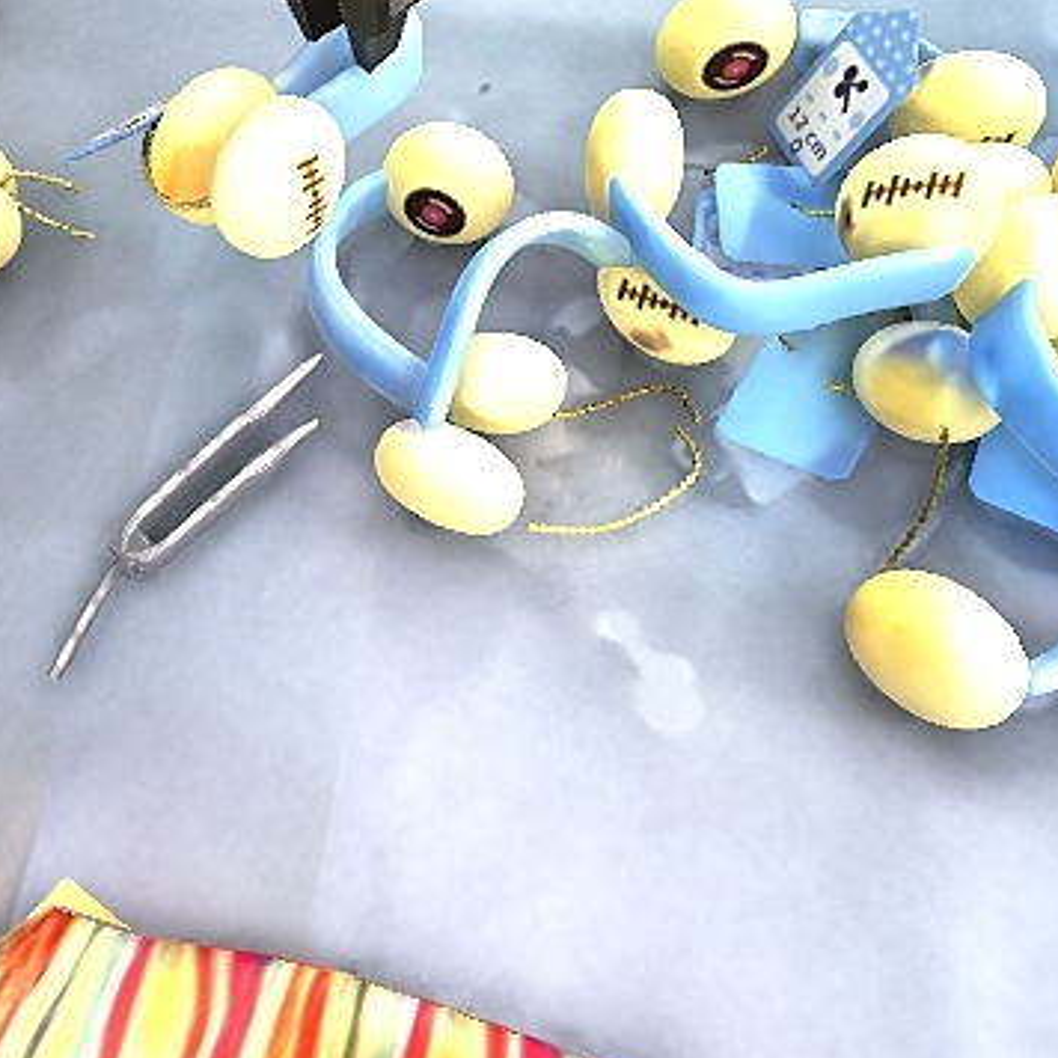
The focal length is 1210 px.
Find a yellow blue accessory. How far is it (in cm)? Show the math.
Position in the image: (245, 167)
Edges: (226, 68), (318, 228)
Span in pixels = sqrt((318 - 226)^2 + (228 - 68)^2) = 185 px
Actual span: about 4.7 cm
Distance from the camera = focal length * actual span / span in pixels = 1210 * 4.7 / 185 = 30.7 cm
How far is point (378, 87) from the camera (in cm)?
33.1
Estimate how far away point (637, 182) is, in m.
0.358
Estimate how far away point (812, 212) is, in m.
0.388
